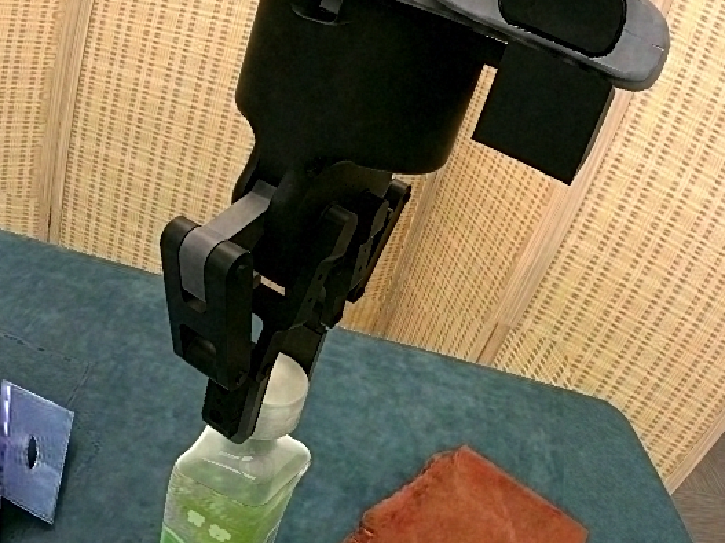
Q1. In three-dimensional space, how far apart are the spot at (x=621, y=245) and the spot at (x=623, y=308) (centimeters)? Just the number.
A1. 11.5

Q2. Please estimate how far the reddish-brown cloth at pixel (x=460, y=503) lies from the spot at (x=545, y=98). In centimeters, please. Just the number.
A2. 38.6

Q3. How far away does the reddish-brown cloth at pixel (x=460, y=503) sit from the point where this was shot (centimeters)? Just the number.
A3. 43.0

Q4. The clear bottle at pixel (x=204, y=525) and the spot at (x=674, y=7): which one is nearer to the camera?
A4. clear bottle at pixel (x=204, y=525)

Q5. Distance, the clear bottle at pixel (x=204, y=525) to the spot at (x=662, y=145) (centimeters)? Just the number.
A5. 90.3

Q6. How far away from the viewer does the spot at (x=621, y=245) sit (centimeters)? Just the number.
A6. 93.1

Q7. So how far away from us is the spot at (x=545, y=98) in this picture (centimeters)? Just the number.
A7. 11.9

